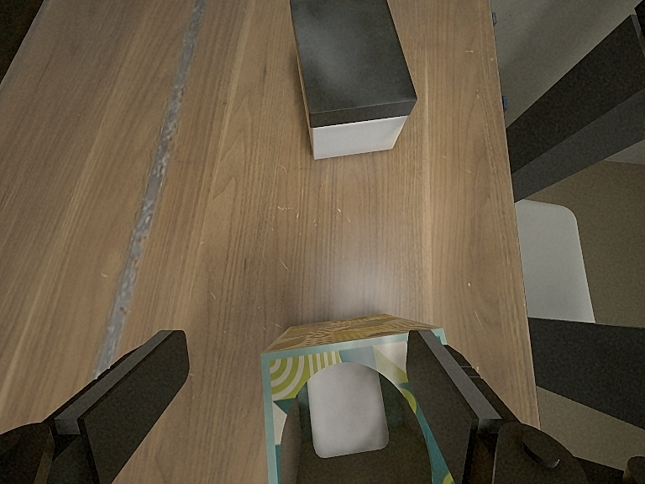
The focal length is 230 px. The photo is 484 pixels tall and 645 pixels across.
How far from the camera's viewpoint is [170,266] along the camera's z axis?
0.902ft

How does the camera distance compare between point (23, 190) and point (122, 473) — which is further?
point (23, 190)

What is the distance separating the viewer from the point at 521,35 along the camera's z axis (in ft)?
2.569

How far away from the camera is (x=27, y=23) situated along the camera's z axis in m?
0.369

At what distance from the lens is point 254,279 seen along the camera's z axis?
272mm

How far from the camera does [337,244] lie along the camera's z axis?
0.927 ft

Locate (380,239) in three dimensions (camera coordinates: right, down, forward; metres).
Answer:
(0.072, -0.003, 0.284)

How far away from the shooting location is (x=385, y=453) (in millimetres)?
199

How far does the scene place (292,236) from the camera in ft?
0.934

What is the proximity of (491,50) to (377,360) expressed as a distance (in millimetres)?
488

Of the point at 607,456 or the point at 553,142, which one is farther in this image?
the point at 607,456

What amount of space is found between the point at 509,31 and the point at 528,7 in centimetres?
6.5

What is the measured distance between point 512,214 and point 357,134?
0.222m

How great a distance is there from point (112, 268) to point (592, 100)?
2.693 feet

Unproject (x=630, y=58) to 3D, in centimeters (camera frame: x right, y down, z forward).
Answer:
(50.3, -30.0, 37.6)

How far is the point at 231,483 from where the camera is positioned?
0.738 ft

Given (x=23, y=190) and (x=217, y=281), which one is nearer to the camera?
(x=217, y=281)
